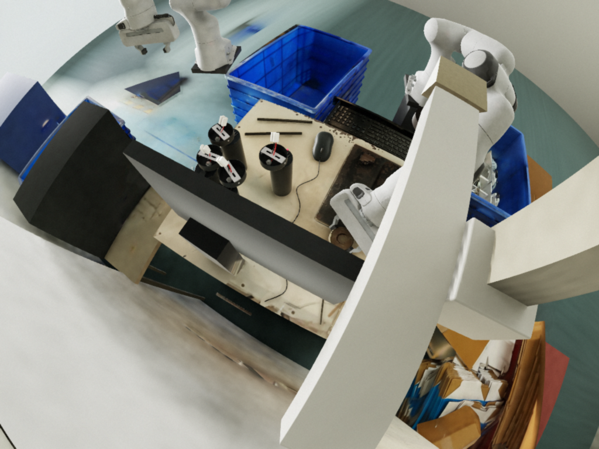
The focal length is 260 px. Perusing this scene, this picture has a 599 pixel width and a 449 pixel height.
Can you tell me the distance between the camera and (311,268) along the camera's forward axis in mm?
360

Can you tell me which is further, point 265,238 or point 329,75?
point 329,75

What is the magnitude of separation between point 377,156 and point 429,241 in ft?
2.14

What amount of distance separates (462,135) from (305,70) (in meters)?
1.44

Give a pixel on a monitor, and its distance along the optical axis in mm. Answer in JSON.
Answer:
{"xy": [289, 257], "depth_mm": 367}

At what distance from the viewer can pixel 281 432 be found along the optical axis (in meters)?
0.20

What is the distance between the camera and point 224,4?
2.250 ft

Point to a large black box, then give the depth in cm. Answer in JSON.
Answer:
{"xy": [74, 204], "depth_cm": 54.0}

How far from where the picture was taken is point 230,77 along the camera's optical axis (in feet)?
3.27

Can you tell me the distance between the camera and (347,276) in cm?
31.0

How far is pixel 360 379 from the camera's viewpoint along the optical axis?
0.20 meters

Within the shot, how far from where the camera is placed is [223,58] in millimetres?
945

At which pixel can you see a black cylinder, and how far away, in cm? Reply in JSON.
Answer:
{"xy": [276, 155], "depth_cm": 60.1}

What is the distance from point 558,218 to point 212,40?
1160 millimetres

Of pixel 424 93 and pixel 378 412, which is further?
pixel 424 93

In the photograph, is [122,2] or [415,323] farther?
[122,2]

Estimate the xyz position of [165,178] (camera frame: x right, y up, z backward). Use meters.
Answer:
(-0.197, 0.068, -0.351)

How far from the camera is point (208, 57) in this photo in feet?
2.97

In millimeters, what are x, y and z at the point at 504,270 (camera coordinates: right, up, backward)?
(201, -46, -202)

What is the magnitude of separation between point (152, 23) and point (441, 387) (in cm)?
182.8
